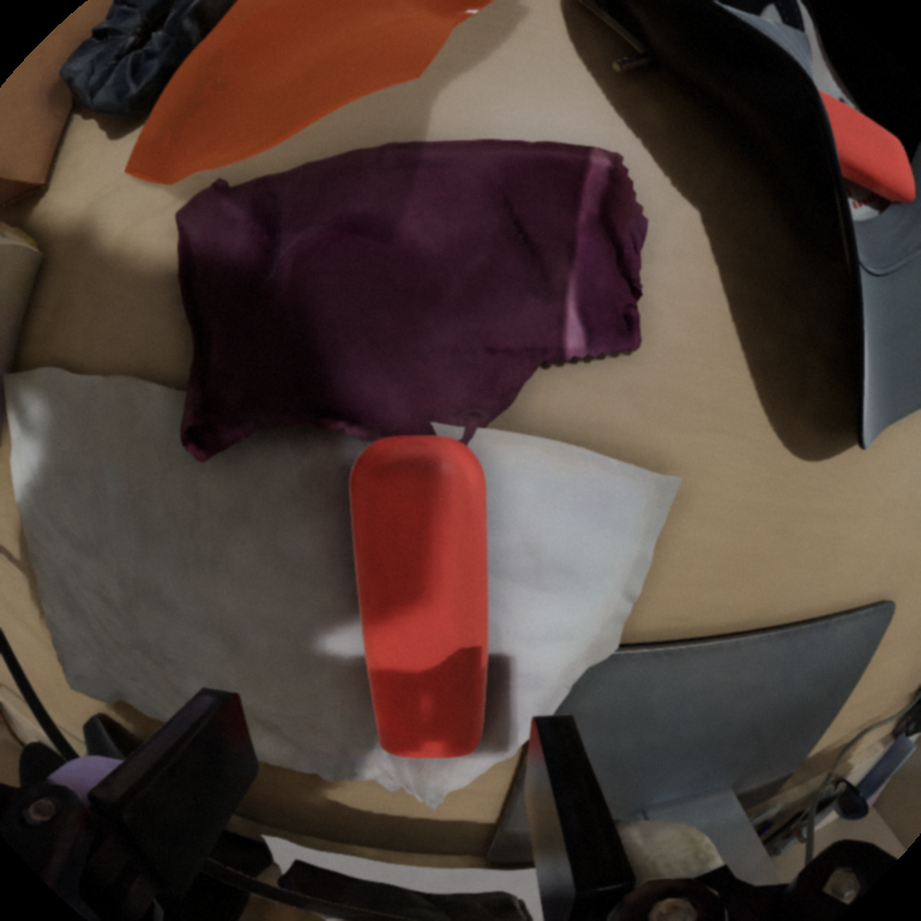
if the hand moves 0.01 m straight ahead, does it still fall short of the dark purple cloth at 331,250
yes

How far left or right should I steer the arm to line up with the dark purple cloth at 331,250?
left: 0.017 m

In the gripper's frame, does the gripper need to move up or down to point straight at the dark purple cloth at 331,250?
up

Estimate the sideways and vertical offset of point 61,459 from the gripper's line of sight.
left: 0.150 m / up: 0.054 m

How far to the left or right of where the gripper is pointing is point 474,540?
right: 0.019 m

